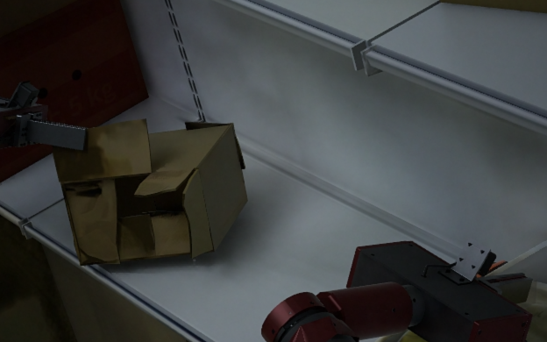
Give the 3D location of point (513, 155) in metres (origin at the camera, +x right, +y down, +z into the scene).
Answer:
(0.246, -0.016, 1.916)

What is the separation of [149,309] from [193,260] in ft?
0.256

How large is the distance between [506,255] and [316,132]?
335 mm

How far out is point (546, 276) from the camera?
6.233ft

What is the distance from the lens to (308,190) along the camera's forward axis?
229.0cm

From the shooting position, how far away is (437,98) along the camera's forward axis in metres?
1.985

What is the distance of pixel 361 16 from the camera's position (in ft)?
4.903

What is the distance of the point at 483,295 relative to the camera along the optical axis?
1.685 meters

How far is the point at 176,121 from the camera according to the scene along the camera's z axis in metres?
2.531

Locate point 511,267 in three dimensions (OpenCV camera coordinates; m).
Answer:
(0.239, 0.097, 1.877)

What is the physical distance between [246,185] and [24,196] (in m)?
0.316

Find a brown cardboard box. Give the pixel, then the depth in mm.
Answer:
(102,186), 2181 mm

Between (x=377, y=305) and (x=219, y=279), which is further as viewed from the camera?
(x=219, y=279)

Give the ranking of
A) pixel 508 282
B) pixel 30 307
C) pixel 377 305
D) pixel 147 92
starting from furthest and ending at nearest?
pixel 30 307, pixel 147 92, pixel 508 282, pixel 377 305

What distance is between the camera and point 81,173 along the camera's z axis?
7.129ft

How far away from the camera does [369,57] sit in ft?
4.724

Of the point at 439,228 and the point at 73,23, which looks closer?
the point at 439,228

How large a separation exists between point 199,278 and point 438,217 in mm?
291
